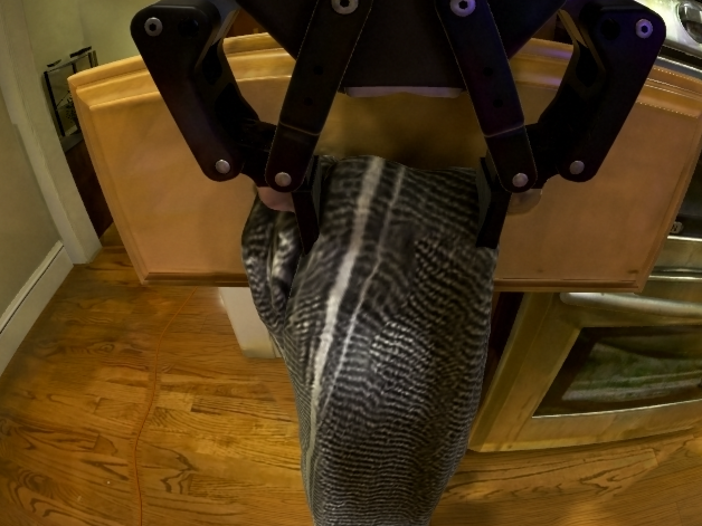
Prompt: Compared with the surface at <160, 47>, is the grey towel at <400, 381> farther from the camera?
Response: yes

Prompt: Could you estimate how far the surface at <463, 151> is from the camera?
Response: 16.0 cm

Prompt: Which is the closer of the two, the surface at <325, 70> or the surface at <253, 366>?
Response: the surface at <325, 70>

